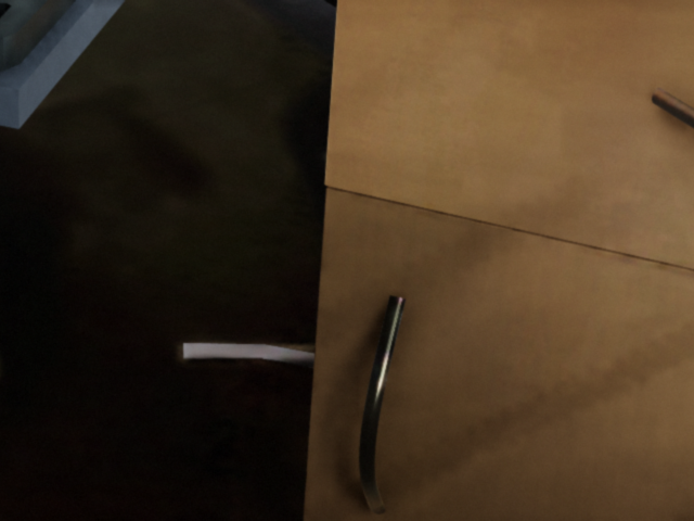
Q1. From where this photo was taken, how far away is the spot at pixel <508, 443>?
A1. 919 millimeters.

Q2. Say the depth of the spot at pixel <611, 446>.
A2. 902 millimeters.

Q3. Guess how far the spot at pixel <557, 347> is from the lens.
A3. 886 millimeters.

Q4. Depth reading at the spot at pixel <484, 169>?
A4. 855 millimeters.

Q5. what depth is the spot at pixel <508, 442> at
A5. 918 millimeters.

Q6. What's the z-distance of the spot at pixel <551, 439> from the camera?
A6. 910 millimeters.

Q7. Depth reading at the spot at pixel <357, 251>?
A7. 894 millimeters.

